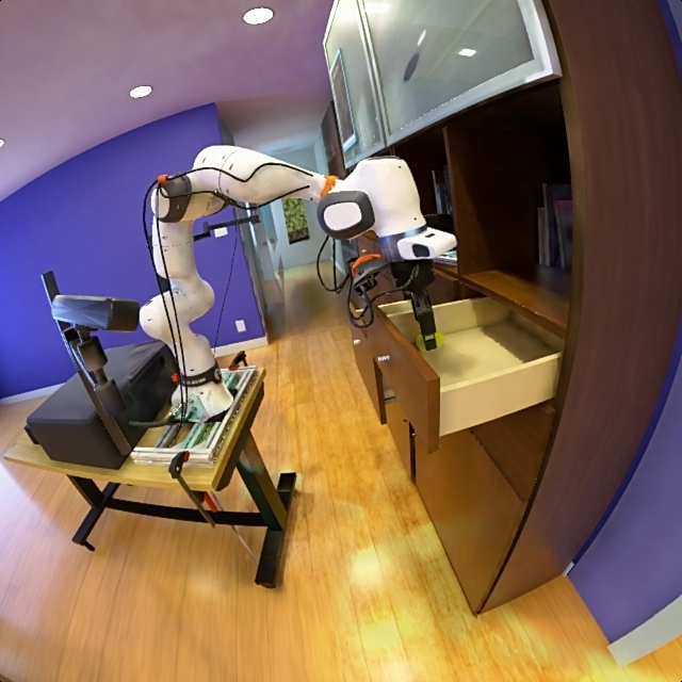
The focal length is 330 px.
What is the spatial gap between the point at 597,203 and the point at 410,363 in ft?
1.076

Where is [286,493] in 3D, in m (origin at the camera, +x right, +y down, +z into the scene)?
(-0.251, 0.699, 1.395)

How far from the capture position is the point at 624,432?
50.7 cm

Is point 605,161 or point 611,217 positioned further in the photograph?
point 611,217

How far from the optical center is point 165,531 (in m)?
1.340

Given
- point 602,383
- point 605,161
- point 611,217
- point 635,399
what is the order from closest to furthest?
point 605,161, point 611,217, point 602,383, point 635,399

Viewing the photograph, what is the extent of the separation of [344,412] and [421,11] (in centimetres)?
203.2

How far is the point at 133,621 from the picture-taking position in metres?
0.850

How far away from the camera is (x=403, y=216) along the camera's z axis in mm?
491

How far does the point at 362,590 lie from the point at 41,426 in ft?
4.251

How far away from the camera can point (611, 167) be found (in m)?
0.283

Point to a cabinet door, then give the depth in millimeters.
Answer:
(472, 528), 800 millimeters

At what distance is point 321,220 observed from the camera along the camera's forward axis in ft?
1.765

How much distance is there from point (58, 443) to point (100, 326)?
973 millimetres

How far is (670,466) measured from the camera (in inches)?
18.04

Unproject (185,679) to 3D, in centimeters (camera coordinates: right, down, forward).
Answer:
(-56.4, 123.2, 65.4)

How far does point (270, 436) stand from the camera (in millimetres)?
1988

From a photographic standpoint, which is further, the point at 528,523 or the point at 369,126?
the point at 369,126
